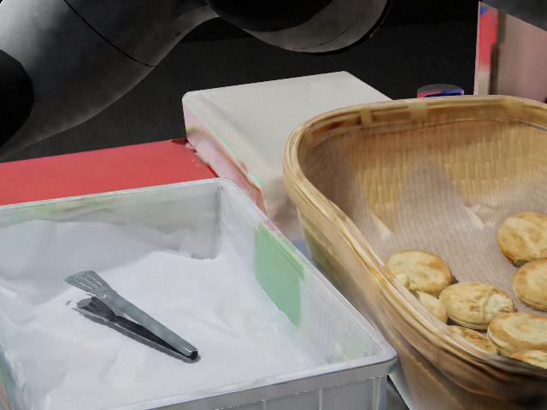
Relative to the camera, the point at column 338, row 169 sits at a depth of 1.41 meters.
The distance between the lens and the point at column 388, row 233 is 1.42 meters.
Between the point at column 431, row 300 and the point at column 513, row 151, the one lying at greater depth is the point at column 513, row 151.
A straight line from the point at column 431, row 300 to the point at column 513, row 151 would be 0.32 meters long.
